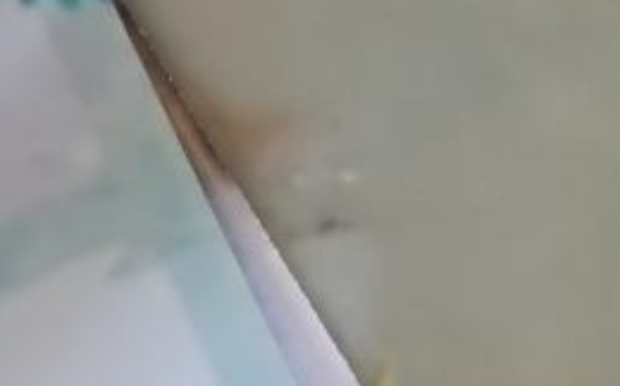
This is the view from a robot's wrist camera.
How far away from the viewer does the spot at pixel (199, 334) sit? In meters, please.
Approximately 0.300m.

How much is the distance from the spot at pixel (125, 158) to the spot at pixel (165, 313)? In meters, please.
Approximately 0.044m.

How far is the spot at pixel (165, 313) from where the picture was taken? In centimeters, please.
Approximately 30.1cm.

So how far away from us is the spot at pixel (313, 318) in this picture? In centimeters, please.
Approximately 31.0cm.

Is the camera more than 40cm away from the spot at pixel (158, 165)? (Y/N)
N.

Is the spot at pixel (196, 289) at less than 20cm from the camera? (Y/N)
N.

